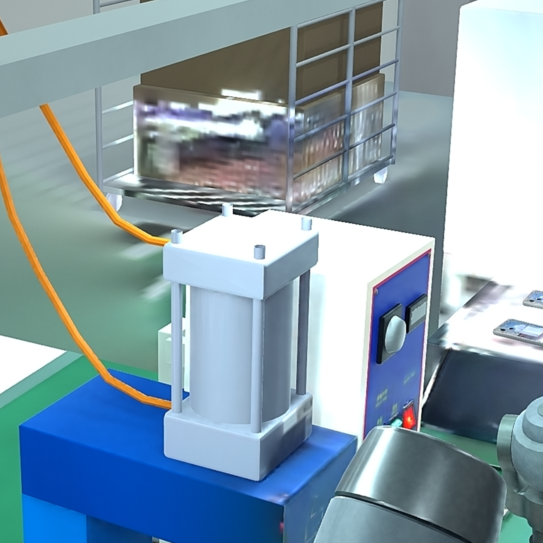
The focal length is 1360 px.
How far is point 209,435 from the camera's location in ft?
3.945

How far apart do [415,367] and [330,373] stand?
153 millimetres

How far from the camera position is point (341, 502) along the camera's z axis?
2.426 ft

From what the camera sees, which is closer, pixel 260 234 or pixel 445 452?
pixel 445 452

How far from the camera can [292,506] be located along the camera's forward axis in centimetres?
117.6

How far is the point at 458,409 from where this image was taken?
7.544ft

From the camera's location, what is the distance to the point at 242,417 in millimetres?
1200

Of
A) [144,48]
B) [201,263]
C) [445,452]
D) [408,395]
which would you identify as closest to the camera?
[445,452]

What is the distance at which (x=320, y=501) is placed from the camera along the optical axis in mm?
1232

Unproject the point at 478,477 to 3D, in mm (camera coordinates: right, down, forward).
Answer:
(111, 111, 731)

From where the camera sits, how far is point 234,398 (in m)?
1.193

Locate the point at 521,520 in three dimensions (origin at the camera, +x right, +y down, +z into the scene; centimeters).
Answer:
(36.8, 36.7, 200.3)

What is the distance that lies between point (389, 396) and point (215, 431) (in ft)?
0.719

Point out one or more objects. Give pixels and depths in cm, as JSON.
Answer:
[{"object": "orange hoses", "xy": [21, 231], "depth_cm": 131.6}]

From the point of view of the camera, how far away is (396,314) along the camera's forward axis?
1.300 m

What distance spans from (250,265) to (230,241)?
53mm

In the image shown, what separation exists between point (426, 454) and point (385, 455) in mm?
23

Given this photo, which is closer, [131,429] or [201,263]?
[201,263]
